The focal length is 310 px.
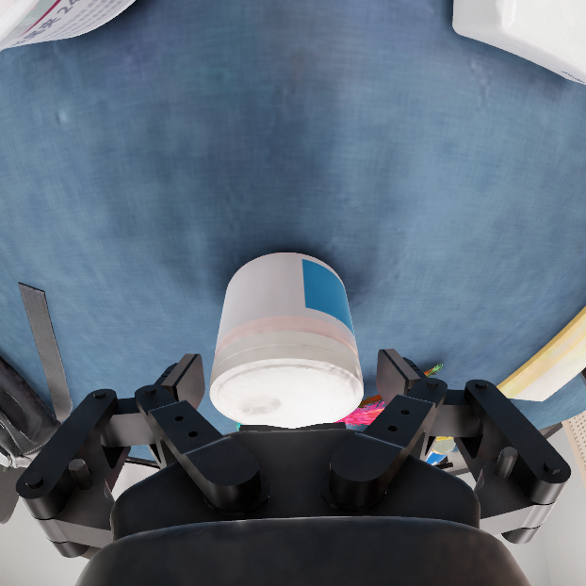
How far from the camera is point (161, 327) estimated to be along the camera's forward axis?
201mm

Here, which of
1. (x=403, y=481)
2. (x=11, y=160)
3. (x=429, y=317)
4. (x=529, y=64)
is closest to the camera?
(x=403, y=481)

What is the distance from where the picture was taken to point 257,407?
0.460ft

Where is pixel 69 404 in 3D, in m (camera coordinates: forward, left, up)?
(0.295, 0.272, -0.136)

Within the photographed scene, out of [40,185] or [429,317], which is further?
[429,317]

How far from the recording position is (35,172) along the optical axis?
0.118 meters

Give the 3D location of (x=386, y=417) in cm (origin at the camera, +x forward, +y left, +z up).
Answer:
(7.6, -2.5, -3.3)

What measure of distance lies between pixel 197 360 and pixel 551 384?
41.2 cm

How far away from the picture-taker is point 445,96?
0.105 meters

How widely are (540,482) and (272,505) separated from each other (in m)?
0.062

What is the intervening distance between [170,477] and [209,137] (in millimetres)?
125

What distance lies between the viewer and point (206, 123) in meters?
0.115

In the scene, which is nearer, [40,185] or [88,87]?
[88,87]

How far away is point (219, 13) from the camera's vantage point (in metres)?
0.083

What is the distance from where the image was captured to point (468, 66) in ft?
0.309

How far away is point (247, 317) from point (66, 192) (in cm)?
11.9

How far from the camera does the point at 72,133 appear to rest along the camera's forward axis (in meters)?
0.109
